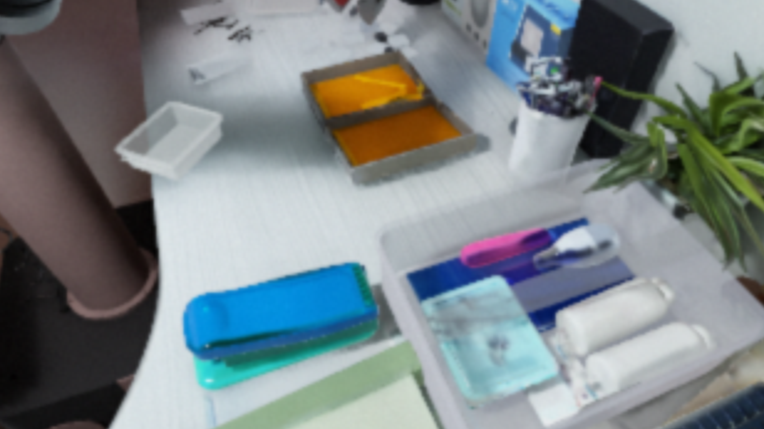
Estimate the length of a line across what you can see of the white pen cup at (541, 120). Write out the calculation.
Actual span ≈ 7.5 cm
Edge pixels: (518, 118), (584, 124)
Apparent span = √((584 − 518)² + (124 − 118)²) = 66 px
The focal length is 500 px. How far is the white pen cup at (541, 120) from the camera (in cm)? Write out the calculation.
Depth = focal length × actual span ÷ apparent span = 500 × 7.5 ÷ 66 = 56.8 cm
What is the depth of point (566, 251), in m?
0.54
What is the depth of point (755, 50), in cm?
49.7
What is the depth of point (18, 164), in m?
0.78
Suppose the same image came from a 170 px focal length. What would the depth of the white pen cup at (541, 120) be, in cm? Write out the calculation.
Depth = focal length × actual span ÷ apparent span = 170 × 7.5 ÷ 66 = 19.3 cm
